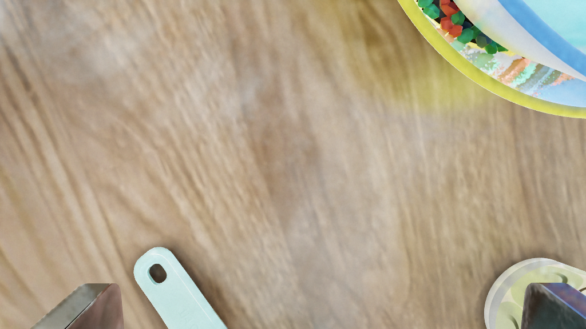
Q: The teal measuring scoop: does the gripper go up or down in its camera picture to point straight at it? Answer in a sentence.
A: Seen from the hand camera, aiming at the teal measuring scoop calls for a shift down.
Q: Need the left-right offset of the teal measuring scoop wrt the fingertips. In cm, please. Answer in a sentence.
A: The side-to-side move that centers the gripper on the teal measuring scoop is 6.0 centimeters left.
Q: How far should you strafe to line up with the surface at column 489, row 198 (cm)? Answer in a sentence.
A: To line the gripper up with the surface at column 489, row 198, it needs to move 9.6 centimeters right.
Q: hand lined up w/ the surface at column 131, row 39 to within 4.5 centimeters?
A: No
